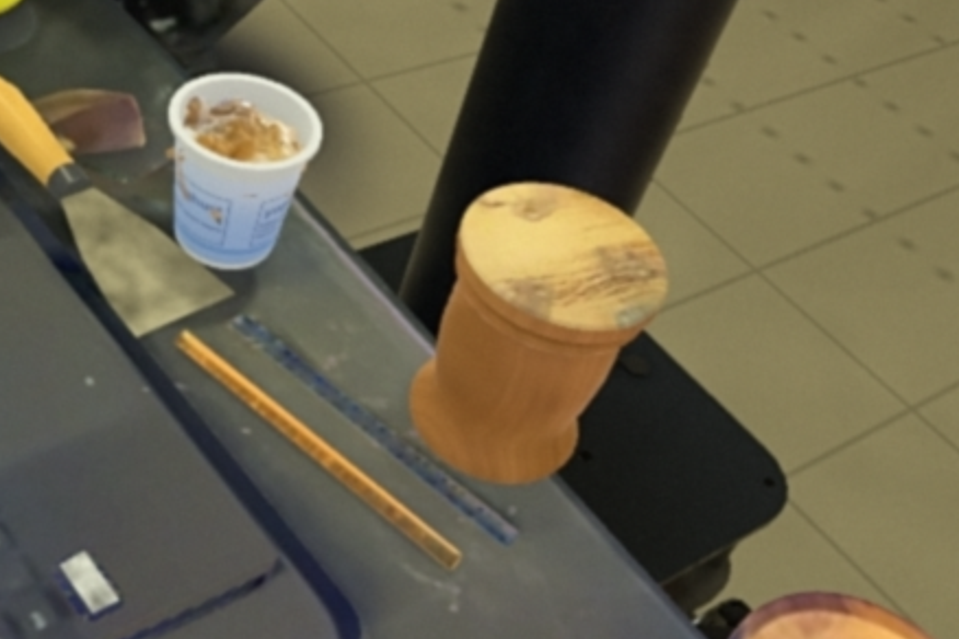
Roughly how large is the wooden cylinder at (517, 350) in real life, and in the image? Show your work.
Real size ≈ 13.8 cm
Edges: (458, 470), (594, 197)
Size in pixels = √((594 - 458)² + (470 - 197)²) = 305 px
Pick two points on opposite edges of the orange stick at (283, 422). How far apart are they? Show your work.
Real size ≈ 17.2 cm
Edges: (177, 336), (457, 563)
Size in pixels = √((457 - 177)² + (563 - 336)²) = 360 px
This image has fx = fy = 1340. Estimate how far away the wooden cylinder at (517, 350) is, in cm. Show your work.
Distance from the camera = focal length · real size / size in pixels = 1340 · 13.8 / 305 = 60.6 cm
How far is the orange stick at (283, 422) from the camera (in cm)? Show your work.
Distance from the camera = focal length · real size / size in pixels = 1340 · 17.2 / 360 = 64.0 cm
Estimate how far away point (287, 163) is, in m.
0.634
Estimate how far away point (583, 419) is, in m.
1.330
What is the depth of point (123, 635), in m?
0.514
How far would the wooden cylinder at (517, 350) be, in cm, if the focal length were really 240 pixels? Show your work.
Distance from the camera = focal length · real size / size in pixels = 240 · 13.8 / 305 = 10.9 cm
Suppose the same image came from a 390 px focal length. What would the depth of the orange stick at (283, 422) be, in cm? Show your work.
Distance from the camera = focal length · real size / size in pixels = 390 · 17.2 / 360 = 18.6 cm
